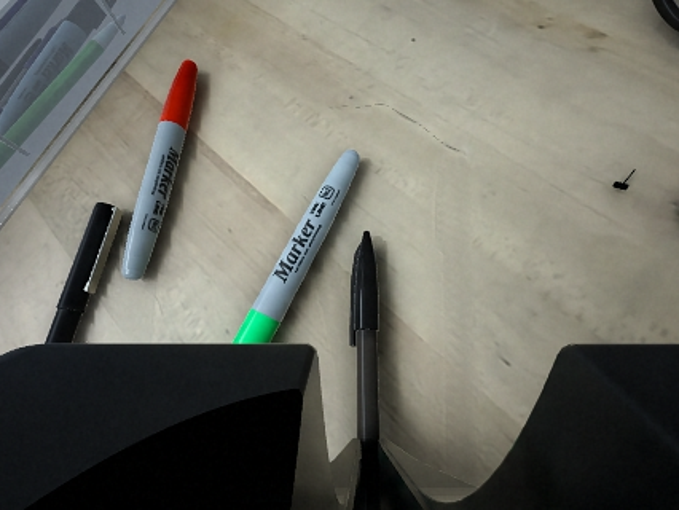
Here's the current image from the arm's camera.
Out of the black pen located at (x=66, y=329) and the green-capped marker located at (x=292, y=263), which is closer to the end effector?
A) the green-capped marker
B) the black pen
Answer:
A
Please find the distance between the red-capped marker located at (x=164, y=168) and the gripper's fingertips.
A) 16.3 centimeters
B) 58.6 centimeters
C) 30.9 centimeters
Answer:
A
